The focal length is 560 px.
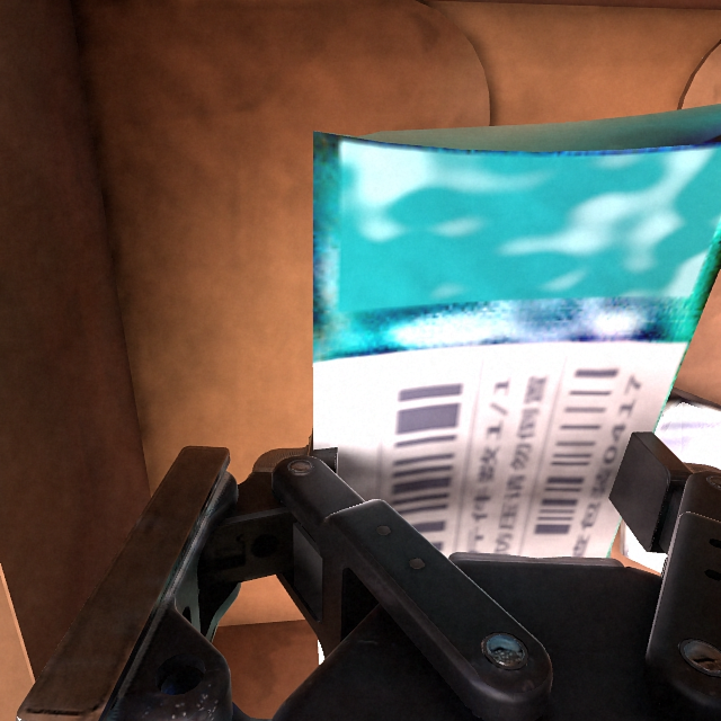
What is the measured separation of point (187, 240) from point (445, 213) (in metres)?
0.12

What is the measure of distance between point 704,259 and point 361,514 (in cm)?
8.9

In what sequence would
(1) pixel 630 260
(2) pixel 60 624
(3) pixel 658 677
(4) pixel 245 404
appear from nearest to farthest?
(3) pixel 658 677 → (1) pixel 630 260 → (2) pixel 60 624 → (4) pixel 245 404

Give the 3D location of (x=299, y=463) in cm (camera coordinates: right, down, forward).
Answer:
(-1.3, 2.1, 11.7)

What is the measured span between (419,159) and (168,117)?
0.12m

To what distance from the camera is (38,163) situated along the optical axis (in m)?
0.14

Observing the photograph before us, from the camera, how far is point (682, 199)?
0.11m

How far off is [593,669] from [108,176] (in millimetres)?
189

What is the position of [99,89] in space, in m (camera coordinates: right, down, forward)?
(-0.082, -0.085, 0.177)

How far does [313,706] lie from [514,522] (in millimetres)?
96

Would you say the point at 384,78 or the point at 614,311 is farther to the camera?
the point at 384,78

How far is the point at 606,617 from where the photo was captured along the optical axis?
85mm

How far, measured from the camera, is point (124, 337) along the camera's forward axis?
20.6cm

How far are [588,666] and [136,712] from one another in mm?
58

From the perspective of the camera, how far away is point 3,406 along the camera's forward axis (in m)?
0.12

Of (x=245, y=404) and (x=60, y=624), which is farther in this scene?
(x=245, y=404)

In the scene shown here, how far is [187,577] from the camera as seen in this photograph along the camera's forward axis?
9.0 centimetres

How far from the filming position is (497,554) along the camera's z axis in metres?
0.10

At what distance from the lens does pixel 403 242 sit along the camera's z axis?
10.4 centimetres

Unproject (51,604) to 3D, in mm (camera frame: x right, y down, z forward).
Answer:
(-77, 61, 141)

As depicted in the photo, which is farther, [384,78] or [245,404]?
[245,404]

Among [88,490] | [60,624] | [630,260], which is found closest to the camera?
[630,260]

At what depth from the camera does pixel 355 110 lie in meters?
0.19
